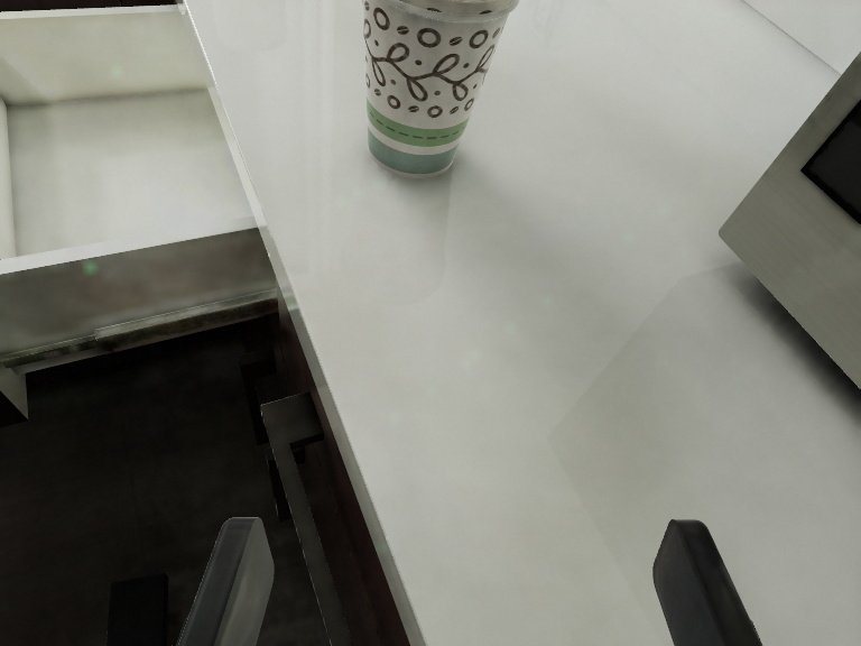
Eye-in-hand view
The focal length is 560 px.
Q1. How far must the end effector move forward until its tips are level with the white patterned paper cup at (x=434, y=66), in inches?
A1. 9.3 in

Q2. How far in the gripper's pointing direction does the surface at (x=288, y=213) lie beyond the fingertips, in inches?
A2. 9.0 in

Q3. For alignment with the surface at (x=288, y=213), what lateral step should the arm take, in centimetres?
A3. Left by 9.1 cm

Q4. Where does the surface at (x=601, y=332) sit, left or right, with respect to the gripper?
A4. Right

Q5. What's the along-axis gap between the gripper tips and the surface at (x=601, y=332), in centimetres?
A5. 17.7 cm

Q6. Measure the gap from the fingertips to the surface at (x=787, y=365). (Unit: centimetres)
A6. 28.4 cm

